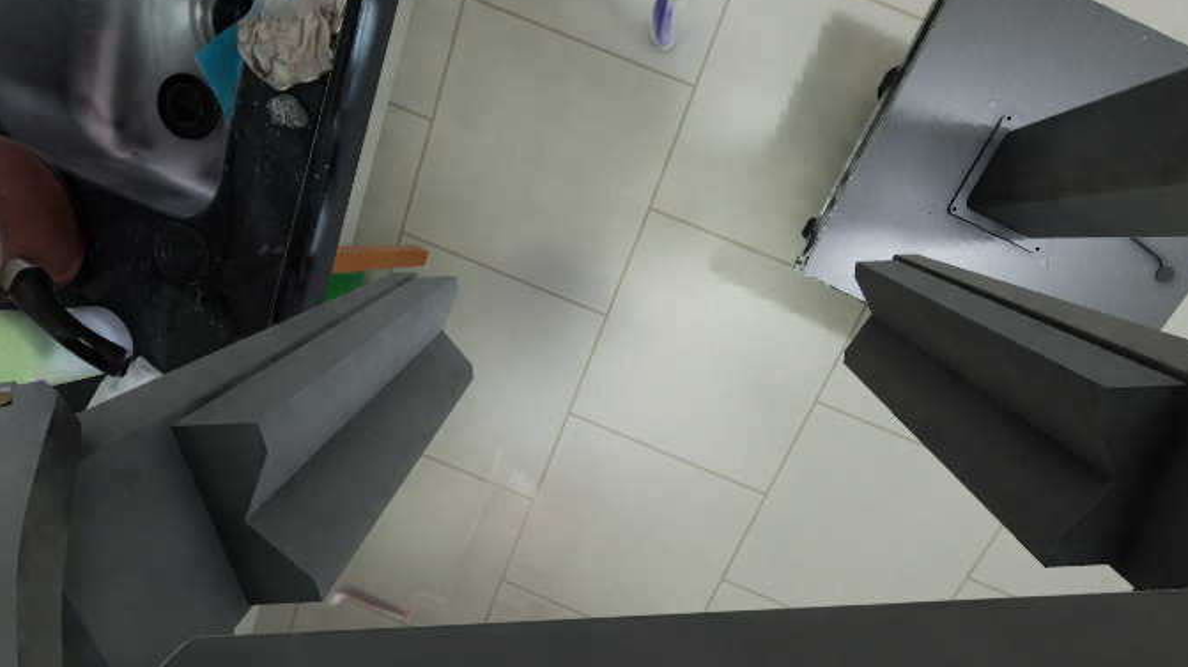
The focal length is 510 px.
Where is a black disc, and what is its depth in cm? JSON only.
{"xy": [188, 121], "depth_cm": 66.4}
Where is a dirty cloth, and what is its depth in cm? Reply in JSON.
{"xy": [298, 34], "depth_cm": 48.9}
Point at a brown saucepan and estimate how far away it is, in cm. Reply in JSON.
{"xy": [46, 255], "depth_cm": 53.5}
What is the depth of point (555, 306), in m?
1.44
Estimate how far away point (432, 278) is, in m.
0.09
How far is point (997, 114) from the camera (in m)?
0.86
